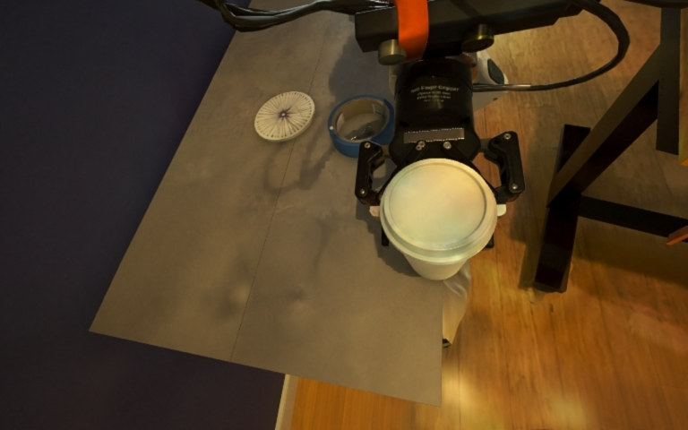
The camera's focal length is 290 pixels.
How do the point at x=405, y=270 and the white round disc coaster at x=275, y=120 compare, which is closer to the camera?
the point at x=405, y=270

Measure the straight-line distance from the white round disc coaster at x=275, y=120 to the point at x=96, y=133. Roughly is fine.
0.24 m

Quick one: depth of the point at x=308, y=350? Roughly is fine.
0.31 m

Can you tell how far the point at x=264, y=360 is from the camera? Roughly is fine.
0.31 m

